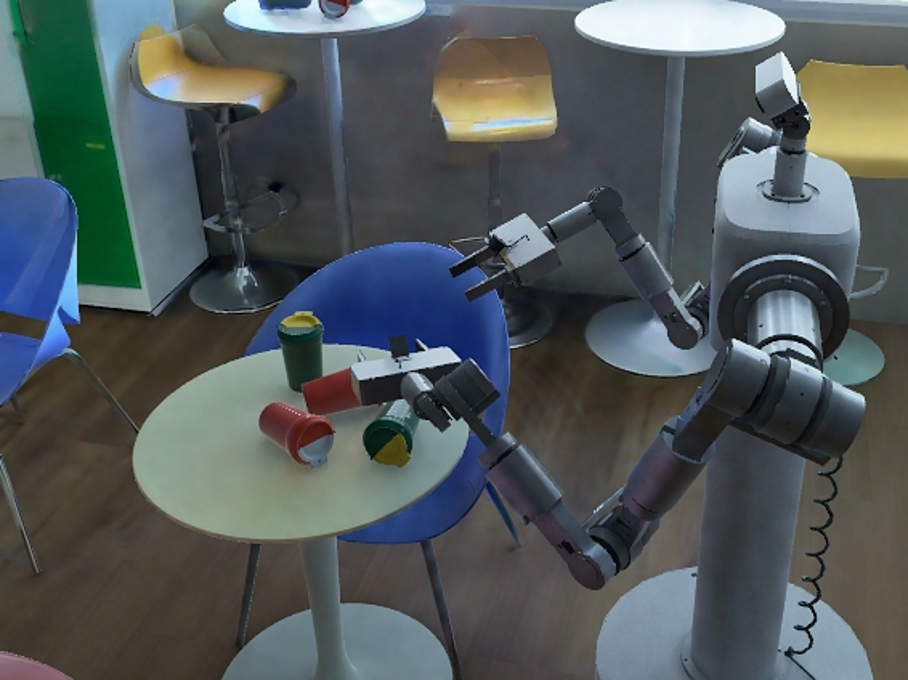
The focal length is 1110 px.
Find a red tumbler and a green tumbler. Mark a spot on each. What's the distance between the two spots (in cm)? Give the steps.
Red tumbler: at (281, 422), depth ~ 193.6 cm
Green tumbler: at (297, 372), depth ~ 211.5 cm
Difference across the image ~ 7.4 cm
Depth difference = 211.5 - 193.6 = 17.9 cm
Straight-line distance = sqrt(difference across the image**2 + depth difference**2) = sqrt(7.4**2 + 17.9**2) = 19.4 cm
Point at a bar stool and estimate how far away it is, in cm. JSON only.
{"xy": [238, 103], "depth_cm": 347.3}
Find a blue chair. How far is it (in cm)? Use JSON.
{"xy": [34, 267], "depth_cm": 288.3}
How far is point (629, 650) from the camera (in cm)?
210.1
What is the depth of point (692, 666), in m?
2.050
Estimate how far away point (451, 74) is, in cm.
350.3
